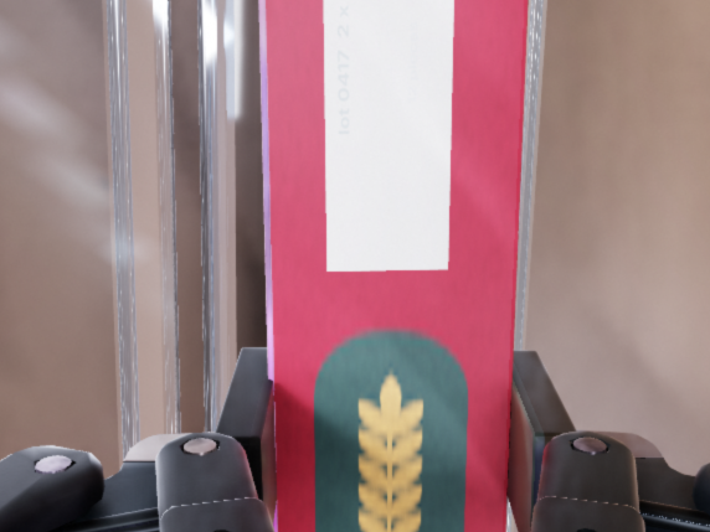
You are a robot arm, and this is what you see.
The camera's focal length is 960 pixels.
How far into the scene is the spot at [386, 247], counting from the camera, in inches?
5.9 inches.

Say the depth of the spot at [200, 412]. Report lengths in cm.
26.5 centimeters.

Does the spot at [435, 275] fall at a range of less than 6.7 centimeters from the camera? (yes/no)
No.

